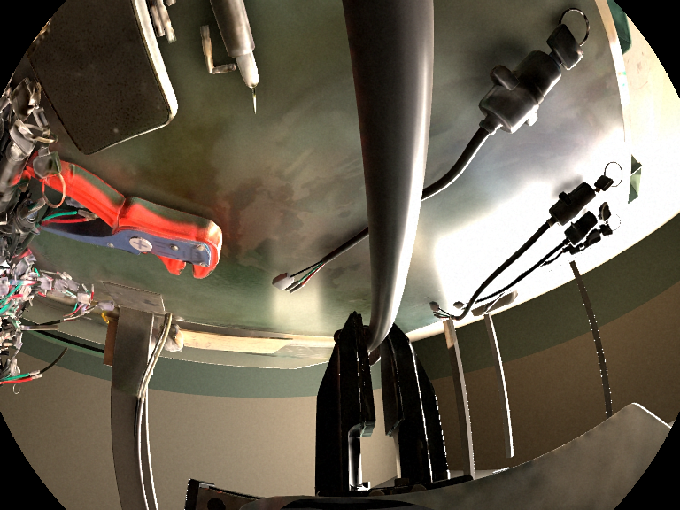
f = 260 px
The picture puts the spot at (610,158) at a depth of 13 centimeters.
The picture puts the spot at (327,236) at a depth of 22 centimeters.
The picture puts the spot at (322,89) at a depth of 11 centimeters.
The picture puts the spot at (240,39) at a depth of 7 centimeters.
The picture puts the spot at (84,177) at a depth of 11 centimeters.
